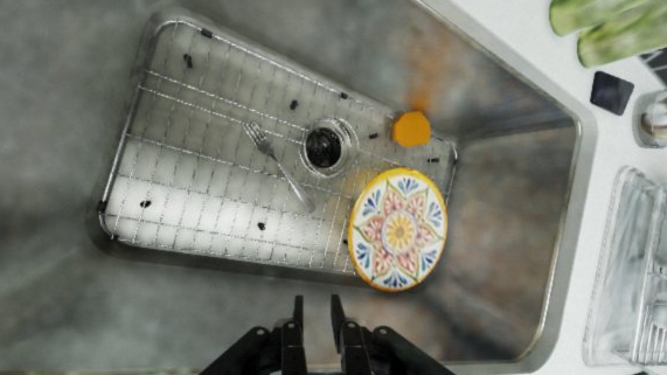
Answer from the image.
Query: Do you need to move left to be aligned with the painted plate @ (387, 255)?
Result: no
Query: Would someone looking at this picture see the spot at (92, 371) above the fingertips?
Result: No.
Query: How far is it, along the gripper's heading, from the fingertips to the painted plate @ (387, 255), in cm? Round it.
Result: 31cm forward.
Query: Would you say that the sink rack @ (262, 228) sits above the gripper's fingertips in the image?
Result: Yes.
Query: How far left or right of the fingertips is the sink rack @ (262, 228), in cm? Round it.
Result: Estimate: 9cm left.
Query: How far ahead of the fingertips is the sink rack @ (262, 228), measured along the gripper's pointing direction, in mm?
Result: I'd say 220mm.
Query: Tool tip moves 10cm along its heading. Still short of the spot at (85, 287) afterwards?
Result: no
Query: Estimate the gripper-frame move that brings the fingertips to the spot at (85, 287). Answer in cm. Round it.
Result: Shift 26cm left, 2cm down and 7cm forward.
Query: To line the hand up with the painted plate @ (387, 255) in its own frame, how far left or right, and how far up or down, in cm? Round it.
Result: Move the gripper 17cm right and 6cm down.
